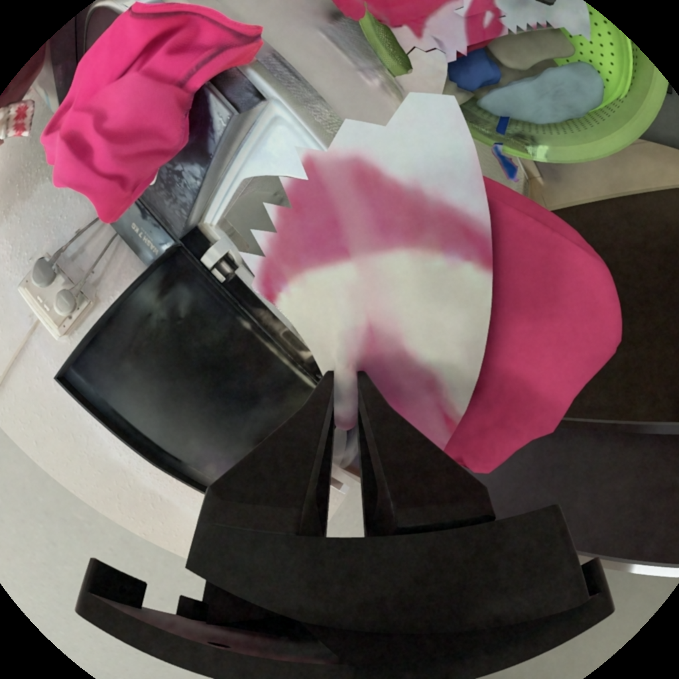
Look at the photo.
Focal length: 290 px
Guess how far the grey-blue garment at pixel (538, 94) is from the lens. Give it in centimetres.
24.1 centimetres
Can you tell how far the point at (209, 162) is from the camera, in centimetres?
21.9 centimetres
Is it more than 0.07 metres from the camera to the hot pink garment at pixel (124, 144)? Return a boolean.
true
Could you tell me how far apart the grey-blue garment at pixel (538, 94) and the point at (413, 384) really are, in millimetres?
481 millimetres
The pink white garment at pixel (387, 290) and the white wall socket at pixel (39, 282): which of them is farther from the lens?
the white wall socket
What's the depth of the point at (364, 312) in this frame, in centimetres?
10.8 centimetres
